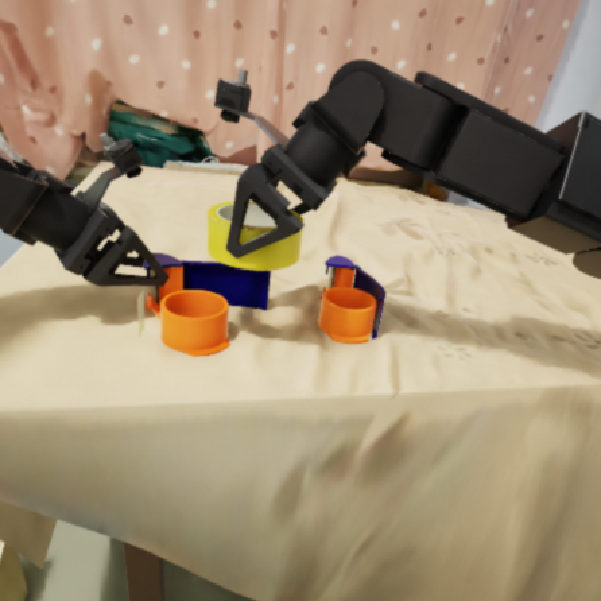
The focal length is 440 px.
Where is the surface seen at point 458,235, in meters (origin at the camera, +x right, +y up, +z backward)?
(0.376, 0.153, -1.013)

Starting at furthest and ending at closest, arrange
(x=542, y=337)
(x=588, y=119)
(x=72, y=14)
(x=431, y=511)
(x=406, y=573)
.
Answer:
(x=72, y=14) → (x=542, y=337) → (x=406, y=573) → (x=431, y=511) → (x=588, y=119)

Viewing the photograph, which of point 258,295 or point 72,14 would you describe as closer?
point 258,295

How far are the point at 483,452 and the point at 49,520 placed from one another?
2.412 feet

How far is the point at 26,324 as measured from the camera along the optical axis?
499 millimetres

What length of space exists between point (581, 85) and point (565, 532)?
1.419 metres

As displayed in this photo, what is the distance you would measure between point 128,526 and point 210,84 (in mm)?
1137

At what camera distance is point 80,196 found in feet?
1.701

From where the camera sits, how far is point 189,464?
434 mm

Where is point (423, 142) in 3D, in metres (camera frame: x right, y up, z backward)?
(0.110, 0.138, -0.386)

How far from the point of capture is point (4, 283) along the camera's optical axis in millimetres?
574

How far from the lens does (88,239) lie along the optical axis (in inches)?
17.93

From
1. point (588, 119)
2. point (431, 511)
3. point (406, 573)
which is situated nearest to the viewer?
point (588, 119)

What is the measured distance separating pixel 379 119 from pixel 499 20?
1.057 metres

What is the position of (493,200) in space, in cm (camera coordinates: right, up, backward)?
(18.3, 9.4, -40.2)

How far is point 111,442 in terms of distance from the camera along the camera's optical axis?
410mm

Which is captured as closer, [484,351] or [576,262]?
[576,262]

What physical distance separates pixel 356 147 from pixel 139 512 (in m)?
0.402

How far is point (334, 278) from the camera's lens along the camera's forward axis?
2.113 feet

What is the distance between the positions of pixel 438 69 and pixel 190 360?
114.0 centimetres

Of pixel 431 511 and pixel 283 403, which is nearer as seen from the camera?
pixel 283 403

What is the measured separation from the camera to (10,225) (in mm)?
430

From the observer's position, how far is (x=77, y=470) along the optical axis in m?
0.412
